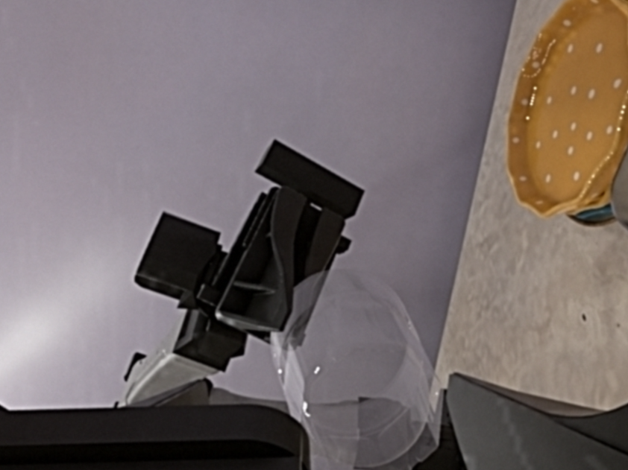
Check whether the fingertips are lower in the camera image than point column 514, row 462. no
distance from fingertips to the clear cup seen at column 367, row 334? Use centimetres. ~5.7 centimetres
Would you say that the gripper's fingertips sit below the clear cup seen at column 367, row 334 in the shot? yes
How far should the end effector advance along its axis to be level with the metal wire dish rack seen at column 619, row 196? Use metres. ~0.119 metres
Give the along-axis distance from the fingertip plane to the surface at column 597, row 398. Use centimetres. ~17.3 centimetres
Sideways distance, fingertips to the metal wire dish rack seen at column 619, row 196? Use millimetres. right: 159 millimetres
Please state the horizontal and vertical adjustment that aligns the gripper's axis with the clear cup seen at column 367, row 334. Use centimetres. right: 1.8 centimetres; down: 2.6 centimetres
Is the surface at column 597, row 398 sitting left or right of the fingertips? right
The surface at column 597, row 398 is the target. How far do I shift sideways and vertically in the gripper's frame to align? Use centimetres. right: 23.2 centimetres; down: 22.8 centimetres
